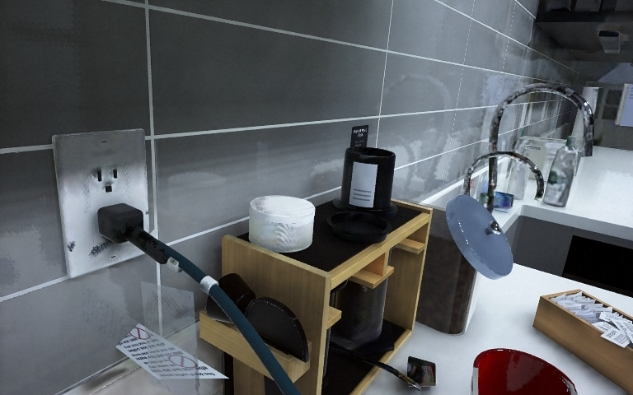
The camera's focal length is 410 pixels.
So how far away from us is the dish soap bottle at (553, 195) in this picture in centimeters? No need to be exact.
Approx. 133 cm.
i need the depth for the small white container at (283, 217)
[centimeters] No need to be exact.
Approx. 39 cm.
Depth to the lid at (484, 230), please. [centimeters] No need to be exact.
Approx. 62 cm.
